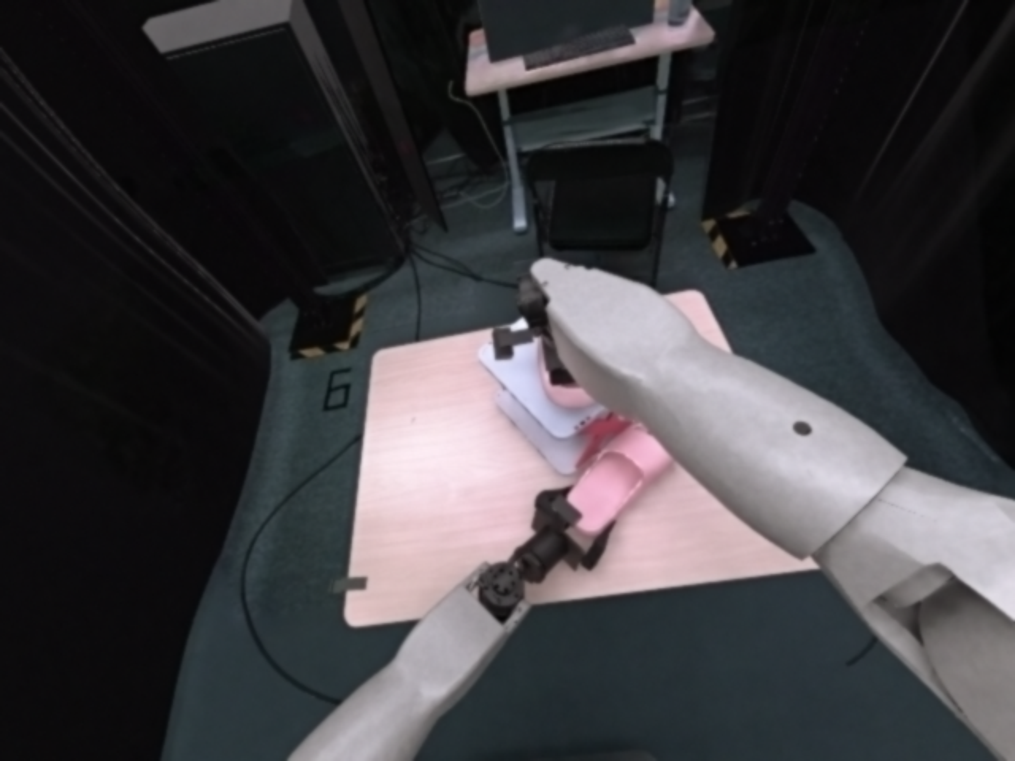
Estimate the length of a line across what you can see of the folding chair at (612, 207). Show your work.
True size ≈ 45.9 cm
Edges: (531, 194), (666, 216)
Size in pixels = √((666 − 531)² + (216 − 194)²) = 137 px
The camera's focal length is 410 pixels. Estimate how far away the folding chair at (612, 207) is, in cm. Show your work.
Distance from the camera = focal length × true size / size in pixels = 410 × 45.9 / 137 = 137.4 cm
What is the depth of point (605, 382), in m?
0.368
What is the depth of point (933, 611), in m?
0.244
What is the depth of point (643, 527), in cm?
70.7
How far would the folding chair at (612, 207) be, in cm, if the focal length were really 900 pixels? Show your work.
Distance from the camera = focal length × true size / size in pixels = 900 × 45.9 / 137 = 301.5 cm
